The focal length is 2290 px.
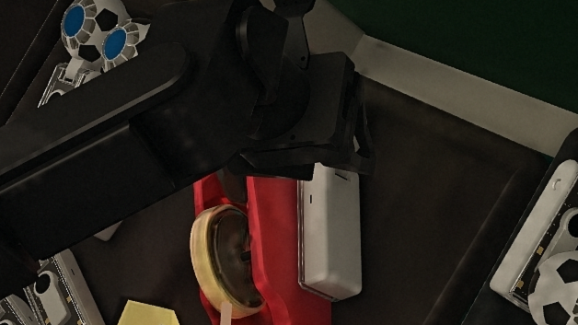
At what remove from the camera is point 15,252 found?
4.641ft

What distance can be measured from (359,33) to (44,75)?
0.335 meters

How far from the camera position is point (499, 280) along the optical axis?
160.8 centimetres

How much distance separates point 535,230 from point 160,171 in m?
0.322

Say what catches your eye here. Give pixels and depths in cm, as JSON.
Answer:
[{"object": "cream tape roll", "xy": [200, 224], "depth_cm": 170.0}]

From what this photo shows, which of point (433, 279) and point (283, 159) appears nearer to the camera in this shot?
point (283, 159)

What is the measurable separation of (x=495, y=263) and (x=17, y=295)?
1.577 ft

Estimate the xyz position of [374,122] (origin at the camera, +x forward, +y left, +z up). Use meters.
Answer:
(1.801, -0.067, 0.031)

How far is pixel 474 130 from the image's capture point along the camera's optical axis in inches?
68.03

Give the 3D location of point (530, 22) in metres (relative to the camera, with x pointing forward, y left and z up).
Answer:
(1.768, -0.187, 0.108)

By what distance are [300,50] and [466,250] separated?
25.5 cm

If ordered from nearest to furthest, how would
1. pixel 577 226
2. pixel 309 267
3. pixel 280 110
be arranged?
pixel 280 110, pixel 577 226, pixel 309 267

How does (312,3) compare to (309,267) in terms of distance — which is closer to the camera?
(312,3)

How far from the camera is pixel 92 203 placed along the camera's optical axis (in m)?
1.410

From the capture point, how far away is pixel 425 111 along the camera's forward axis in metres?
1.764

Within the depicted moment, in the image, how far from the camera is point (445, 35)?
5.949 ft

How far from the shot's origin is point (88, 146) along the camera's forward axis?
1385 mm

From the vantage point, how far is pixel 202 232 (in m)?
1.692
